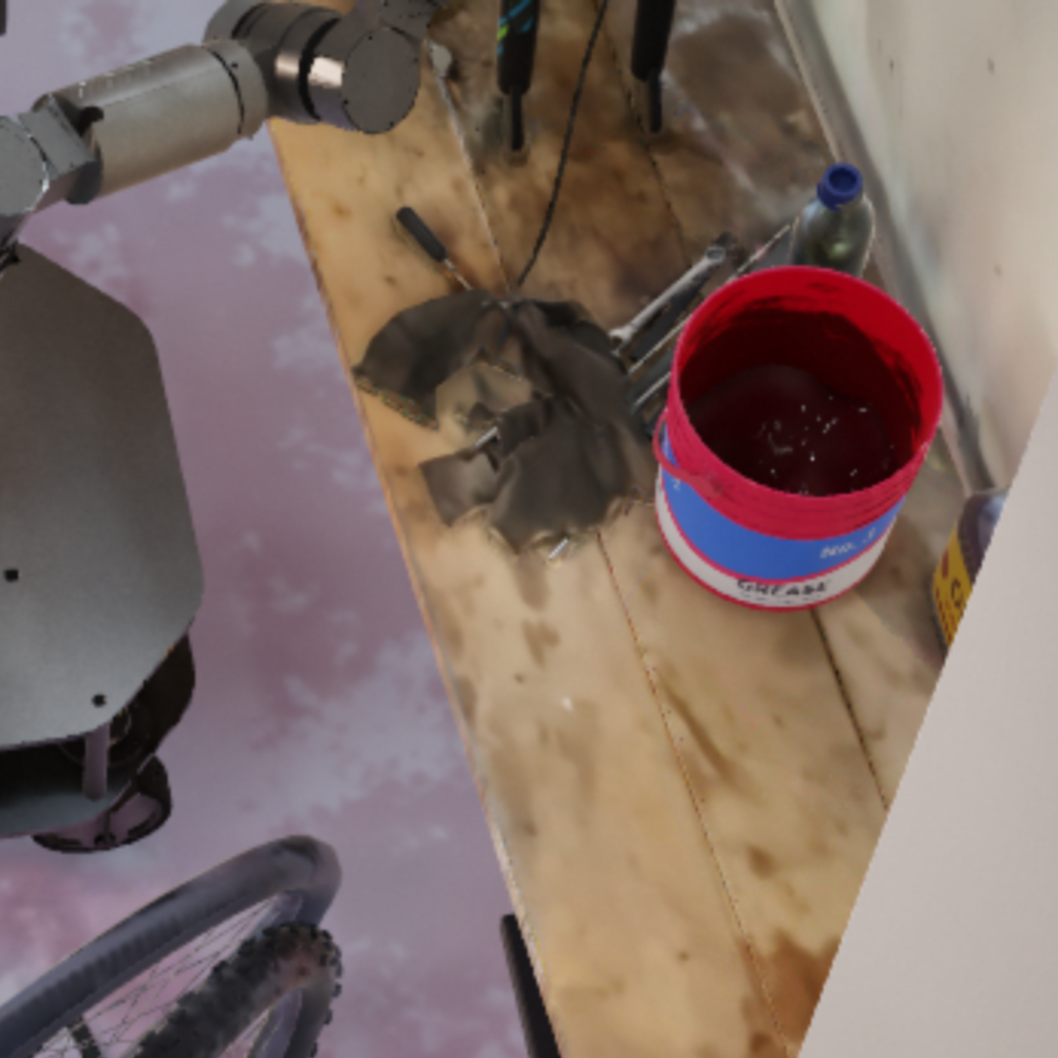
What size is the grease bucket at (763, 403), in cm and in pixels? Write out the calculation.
Actual size ~ 26.2 cm
Edges: (734, 603), (843, 275)
Apparent size = sqrt((843 - 734)**2 + (603 - 275)**2) = 346 px
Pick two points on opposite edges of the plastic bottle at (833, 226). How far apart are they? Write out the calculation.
Actual size ~ 5.8 cm
Edges: (799, 221), (874, 234)
Apparent size = sqrt((874 - 799)**2 + (234 - 221)**2) = 76 px
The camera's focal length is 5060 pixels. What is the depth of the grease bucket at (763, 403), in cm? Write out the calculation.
Distance = focal length * actual size / apparent size = 5060 * 26.2 / 346 = 383.2 cm
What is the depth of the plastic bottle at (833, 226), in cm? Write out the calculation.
Distance = focal length * actual size / apparent size = 5060 * 5.8 / 76 = 386.2 cm
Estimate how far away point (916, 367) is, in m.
3.77
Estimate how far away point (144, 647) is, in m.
4.41
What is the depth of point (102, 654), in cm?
440.0
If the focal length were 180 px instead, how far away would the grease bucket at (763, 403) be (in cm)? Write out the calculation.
Distance = focal length * actual size / apparent size = 180 * 26.2 / 346 = 13.6 cm
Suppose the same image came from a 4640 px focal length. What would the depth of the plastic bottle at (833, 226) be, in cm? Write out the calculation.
Distance = focal length * actual size / apparent size = 4640 * 5.8 / 76 = 354.1 cm
